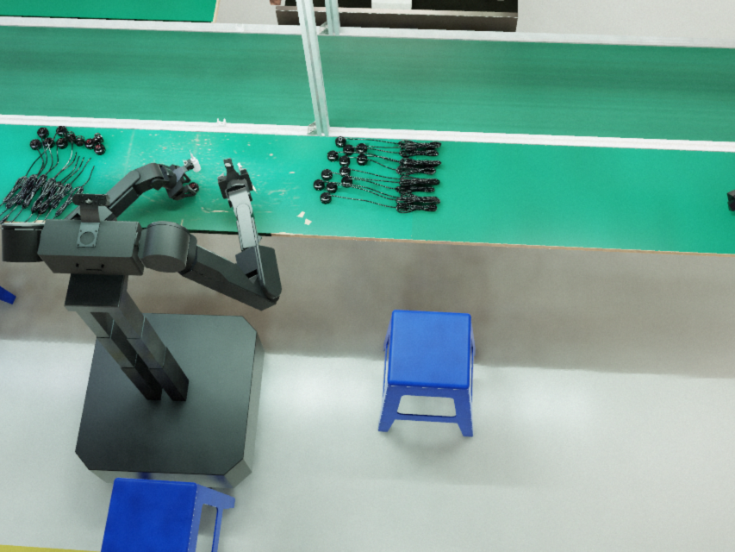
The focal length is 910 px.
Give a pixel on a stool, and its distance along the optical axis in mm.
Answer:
(165,511), 2953 mm

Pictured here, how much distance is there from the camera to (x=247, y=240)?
279.9cm

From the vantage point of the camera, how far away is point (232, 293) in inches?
105.88

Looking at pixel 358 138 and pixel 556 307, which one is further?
pixel 556 307

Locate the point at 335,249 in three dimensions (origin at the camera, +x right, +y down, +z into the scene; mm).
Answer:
(-134, -111, 3839)

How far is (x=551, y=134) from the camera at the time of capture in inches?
125.22

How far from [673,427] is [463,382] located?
93.8 cm

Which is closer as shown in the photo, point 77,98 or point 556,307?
point 77,98

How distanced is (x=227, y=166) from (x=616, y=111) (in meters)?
1.377

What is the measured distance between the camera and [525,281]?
3742 mm

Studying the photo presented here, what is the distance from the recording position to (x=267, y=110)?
3.271 metres

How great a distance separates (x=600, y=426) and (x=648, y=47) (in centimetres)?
142.1

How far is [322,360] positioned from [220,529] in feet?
2.512

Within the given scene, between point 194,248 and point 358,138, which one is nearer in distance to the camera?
point 194,248

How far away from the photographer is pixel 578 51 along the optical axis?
3328mm

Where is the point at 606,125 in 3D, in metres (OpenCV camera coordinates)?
(0.834, -0.525, 3.188)

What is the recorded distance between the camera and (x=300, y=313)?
146.55 inches

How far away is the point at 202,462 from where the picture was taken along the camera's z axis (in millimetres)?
3219
